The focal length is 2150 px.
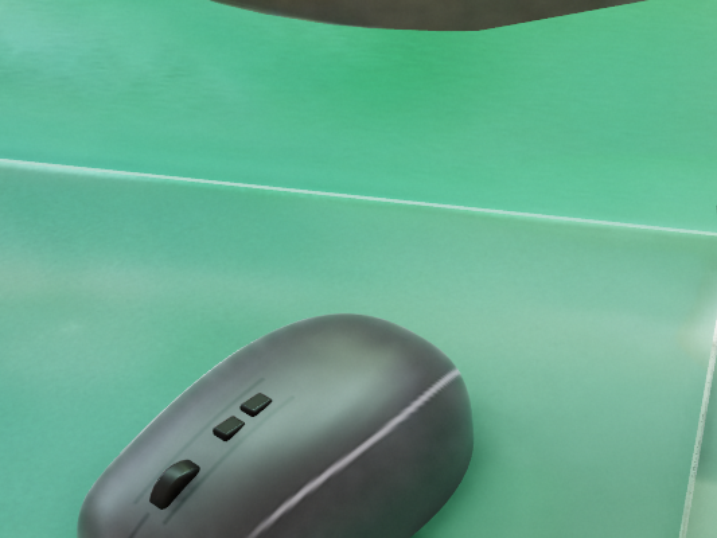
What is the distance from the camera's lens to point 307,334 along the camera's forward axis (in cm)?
59.9

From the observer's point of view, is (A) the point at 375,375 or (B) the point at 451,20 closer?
(B) the point at 451,20

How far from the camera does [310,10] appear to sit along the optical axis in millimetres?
378

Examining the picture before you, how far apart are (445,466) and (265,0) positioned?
242 mm

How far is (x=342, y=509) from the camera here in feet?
1.855

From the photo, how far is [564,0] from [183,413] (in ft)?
0.758

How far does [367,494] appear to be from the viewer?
570mm

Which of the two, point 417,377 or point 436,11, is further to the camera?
point 417,377

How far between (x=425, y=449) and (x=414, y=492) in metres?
0.012

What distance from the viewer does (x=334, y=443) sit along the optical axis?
22.37 inches

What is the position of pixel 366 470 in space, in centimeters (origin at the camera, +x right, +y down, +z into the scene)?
(0.2, 5.3, 56.9)

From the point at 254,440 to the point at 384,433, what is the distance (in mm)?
35

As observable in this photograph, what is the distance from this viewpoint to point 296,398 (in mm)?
577

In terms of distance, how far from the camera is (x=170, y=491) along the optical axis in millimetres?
561

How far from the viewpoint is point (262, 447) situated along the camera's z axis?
0.567 metres

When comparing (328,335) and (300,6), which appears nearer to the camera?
(300,6)

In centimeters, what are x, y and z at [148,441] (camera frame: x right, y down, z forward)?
(-5.7, 4.7, 58.1)

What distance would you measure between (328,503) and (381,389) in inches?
1.44

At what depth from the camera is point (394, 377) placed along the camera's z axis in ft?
1.919

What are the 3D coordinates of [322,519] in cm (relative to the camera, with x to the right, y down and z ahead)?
(-1.0, 6.6, 56.2)

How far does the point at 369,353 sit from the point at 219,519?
67 millimetres
